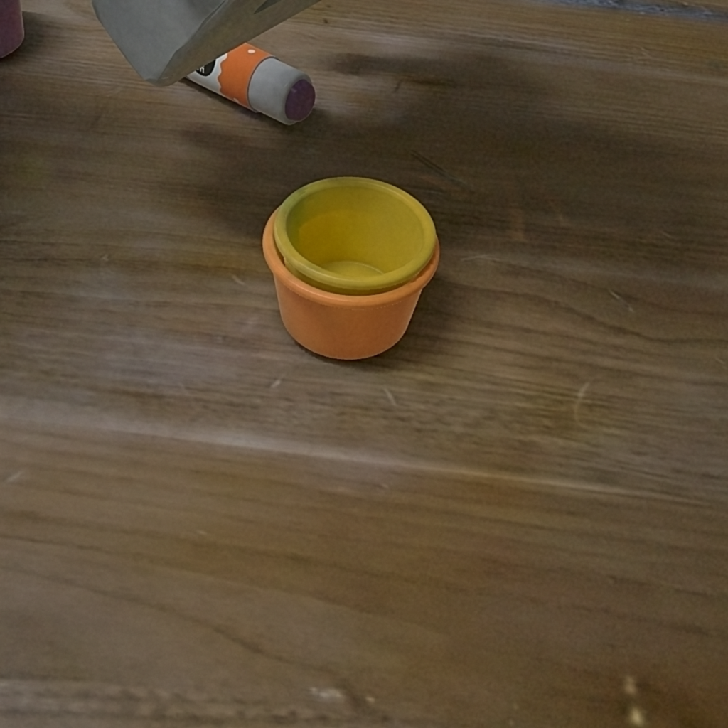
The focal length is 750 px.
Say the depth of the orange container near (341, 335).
Approximately 25.8 centimetres.
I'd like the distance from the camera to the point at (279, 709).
Approximately 19.8 centimetres.
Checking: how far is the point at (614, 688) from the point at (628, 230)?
Approximately 20.5 centimetres.
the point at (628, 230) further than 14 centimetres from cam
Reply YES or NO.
YES.
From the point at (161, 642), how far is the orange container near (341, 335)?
Approximately 11.2 centimetres.
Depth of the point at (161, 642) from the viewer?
Approximately 20.6 centimetres.
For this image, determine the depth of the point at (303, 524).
Approximately 23.2 centimetres.
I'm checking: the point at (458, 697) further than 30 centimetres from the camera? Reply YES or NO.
NO.
